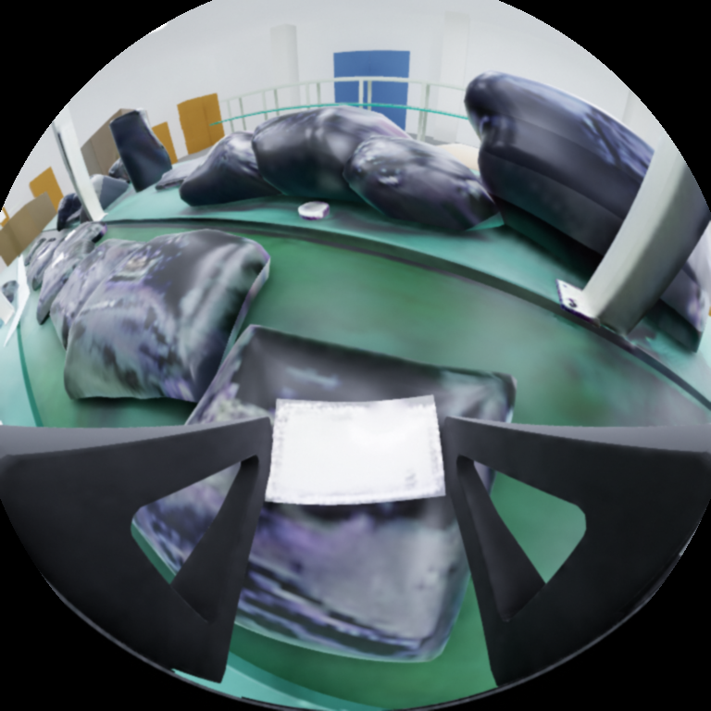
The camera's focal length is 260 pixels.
Operator: For this photo, is the upright dark slab at (146,152) or the point at (357,126) closer to the camera?
Robot: the point at (357,126)
Operator: So how far away from us is the packet at (197,305) in this picture?
Robot: 145 millimetres
Operator: Which is nearer to us in this shot, the point at (465,512) or the white label at (397,433)?
Robot: the point at (465,512)
